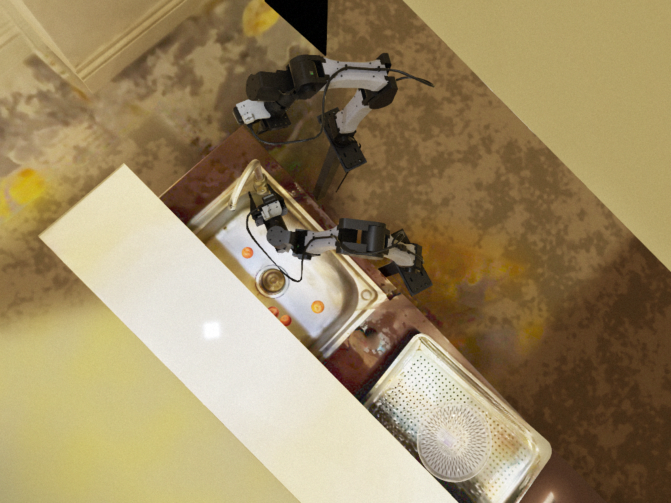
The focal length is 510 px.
check: width of the round patterned plate at 447,454 < 0.1 m?
[A] Yes
[B] No

[B] No

What depth does the camera see the tap spout at 261,176 at?
[A] 1.5 m
[B] 0.8 m

[A] 1.5 m

